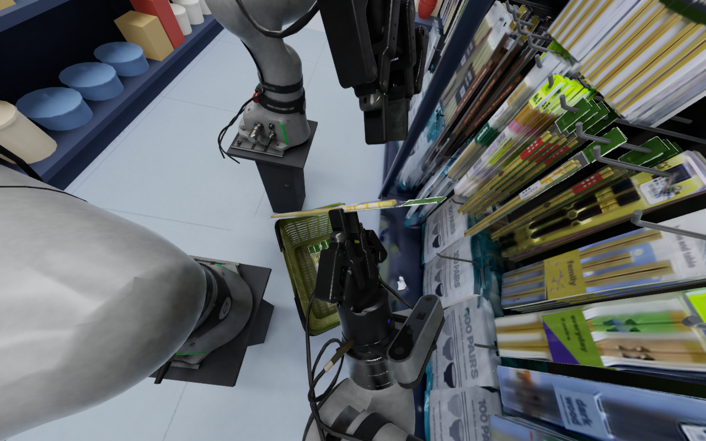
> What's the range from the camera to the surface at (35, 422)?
102 mm
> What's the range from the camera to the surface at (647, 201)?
255 mm
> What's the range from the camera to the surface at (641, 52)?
248 mm
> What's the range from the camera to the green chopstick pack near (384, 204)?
221 mm
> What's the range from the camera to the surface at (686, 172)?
230 mm
